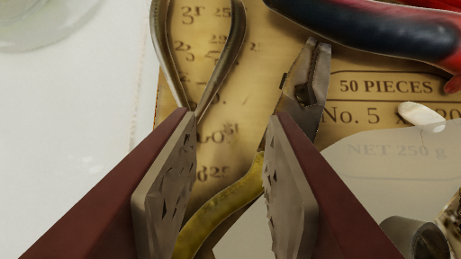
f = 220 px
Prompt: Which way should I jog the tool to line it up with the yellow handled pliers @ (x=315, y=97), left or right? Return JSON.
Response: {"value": "right"}

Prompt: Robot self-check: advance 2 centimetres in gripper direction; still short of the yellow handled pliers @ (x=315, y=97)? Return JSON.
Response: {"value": true}

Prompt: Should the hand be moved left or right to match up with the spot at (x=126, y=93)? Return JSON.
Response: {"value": "left"}

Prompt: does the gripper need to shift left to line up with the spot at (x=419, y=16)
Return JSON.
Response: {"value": false}

